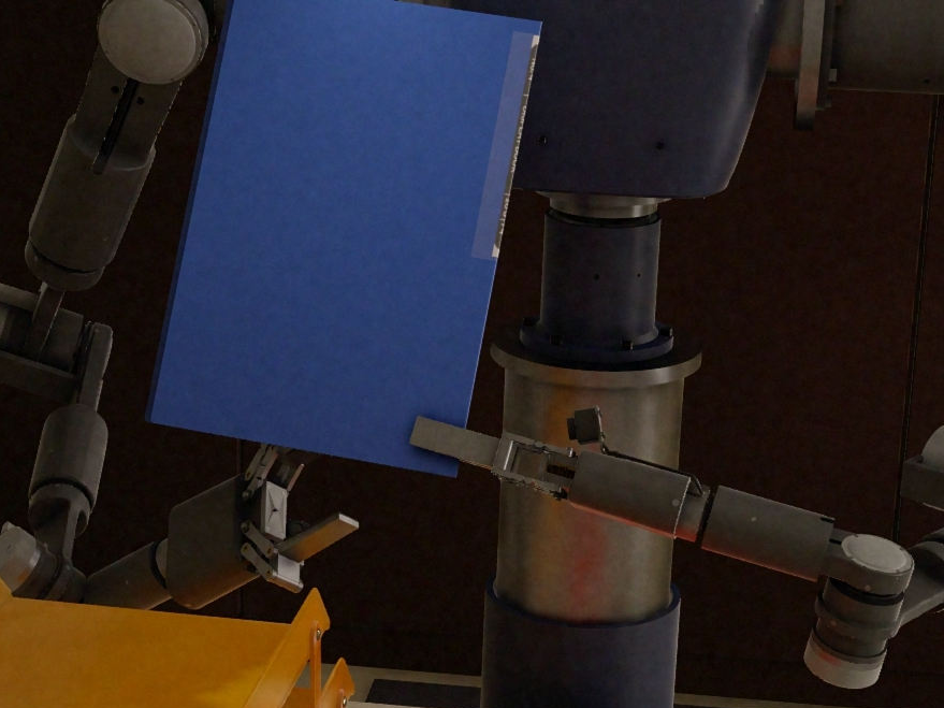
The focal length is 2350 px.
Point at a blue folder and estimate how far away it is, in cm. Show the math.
Pixel: (356, 149)
Endpoints: (189, 192), (499, 251)
Span in pixels = √((499 − 189)² + (251 − 192)²) = 316 px
Physical span ≈ 24.5 cm
Distance from the camera = focal length × physical span ÷ span in pixels = 2350 × 24.5 ÷ 316 = 182.2 cm
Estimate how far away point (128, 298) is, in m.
3.73
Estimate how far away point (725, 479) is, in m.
3.67
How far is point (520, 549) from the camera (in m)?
2.09
